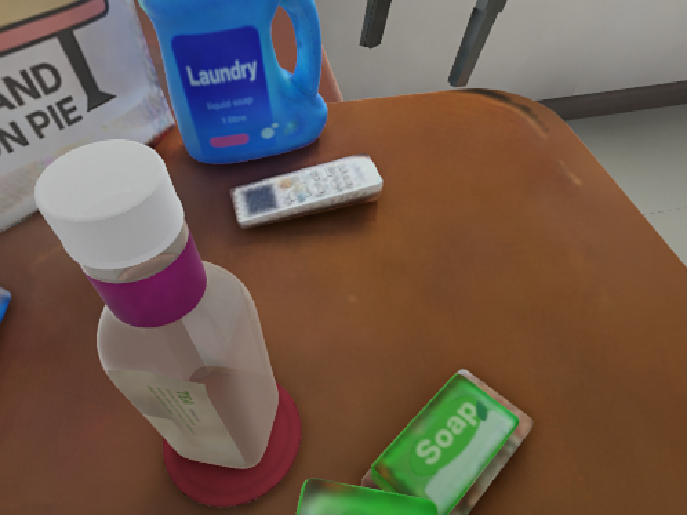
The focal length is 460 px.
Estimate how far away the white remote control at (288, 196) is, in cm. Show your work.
True size ≈ 13.4 cm
Edge pixels: (234, 210), (379, 173)
Size in the image = √((379 − 234)² + (210 − 173)²) = 150 px
Distance = focal length × true size ÷ size in the image = 460 × 13.4 ÷ 150 = 41.1 cm
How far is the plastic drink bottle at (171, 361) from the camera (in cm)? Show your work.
True size ≈ 6.9 cm
Edge pixels: (115, 385), (260, 325)
Size in the image = √((260 − 115)² + (385 − 325)²) = 157 px
Distance = focal length × true size ÷ size in the image = 460 × 6.9 ÷ 157 = 20.2 cm
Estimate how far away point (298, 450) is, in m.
0.300
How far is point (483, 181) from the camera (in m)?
0.446
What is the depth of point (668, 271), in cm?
38.0
